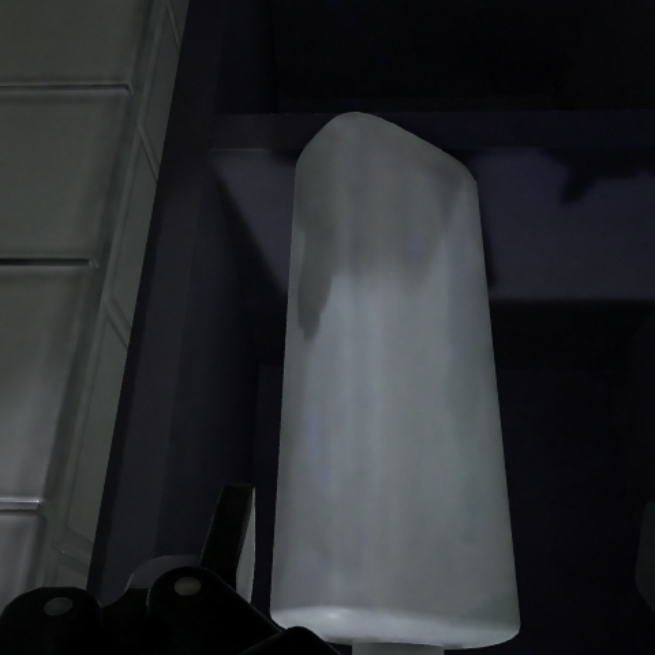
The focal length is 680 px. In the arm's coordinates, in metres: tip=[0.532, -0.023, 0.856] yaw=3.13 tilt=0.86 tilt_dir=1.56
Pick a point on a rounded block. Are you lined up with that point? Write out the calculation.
Rounded block: at (435, 512)
Spot straight below the gripper: above the image
Gap right in the image ≈ 0.005 m
Gap up in the image ≈ -0.030 m
Image right, in the arm's axes = (cos(yaw), sin(yaw)) = (cos(3.13), sin(3.13)) = (-1.000, 0.012)
Image up, in the arm's axes = (-sin(yaw), cos(yaw)) = (-0.012, -1.000)
Move = gap right · image right + gap up · image up = 0.005 · (-1.000, 0.012) + (-0.030) · (-0.012, -1.000) = (-0.005, 0.030) m
Goal = tip + move = (0.532, -0.023) + (-0.005, 0.030) = (0.527, 0.007) m
Distance to move = √((-0.005)² + 0.030²) = 0.030 m
Lined up (within 0.02 m)? 0.030 ≥ 0.02, so no
